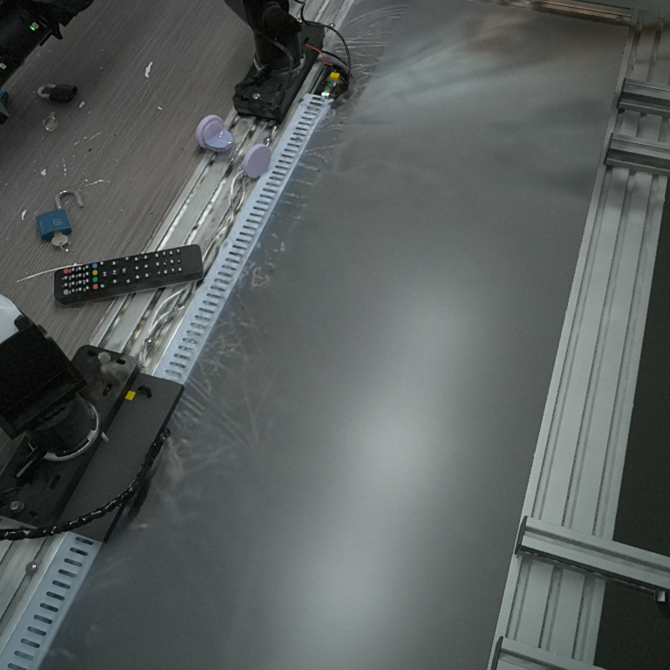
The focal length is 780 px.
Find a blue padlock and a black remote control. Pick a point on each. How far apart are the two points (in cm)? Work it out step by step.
Blue padlock: at (47, 232), depth: about 96.5 cm
Black remote control: at (115, 275), depth: about 91.4 cm
Gap across the image: about 11.6 cm
Depth gap = 96.5 - 91.4 = 5.1 cm
Straight-line distance = sqrt(gap across the image^2 + depth gap^2) = sqrt(11.6^2 + 5.1^2) = 12.7 cm
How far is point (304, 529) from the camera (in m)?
0.759
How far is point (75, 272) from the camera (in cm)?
92.1
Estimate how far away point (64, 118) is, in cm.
110.3
